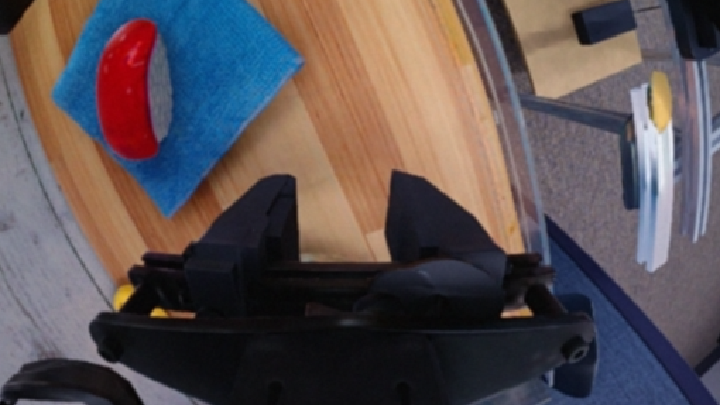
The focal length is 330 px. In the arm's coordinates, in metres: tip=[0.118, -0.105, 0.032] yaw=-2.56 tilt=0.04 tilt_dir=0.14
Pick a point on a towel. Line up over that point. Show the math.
Towel: at (235, 37)
Going straight down, the gripper lands at: (345, 179)
Error right in the image ≈ -0.043 m
Error up in the image ≈ 0.062 m
Image right, in the arm's axes = (cos(yaw), sin(yaw)) = (cos(-2.56), sin(-2.56)) = (-0.836, -0.549)
Image up, in the arm's axes = (-sin(yaw), cos(yaw)) = (0.549, -0.836)
Move = error right * image right + error up * image up = -0.043 * (-0.836, -0.549) + 0.062 * (0.549, -0.836) = (0.070, -0.028) m
Target = tip + move = (0.118, -0.105) + (0.070, -0.028) = (0.188, -0.133) m
Distance to move = sqrt(0.070^2 + (-0.028)^2) = 0.075 m
Lined up already (within 0.02 m)? 0.075 >= 0.02, so no
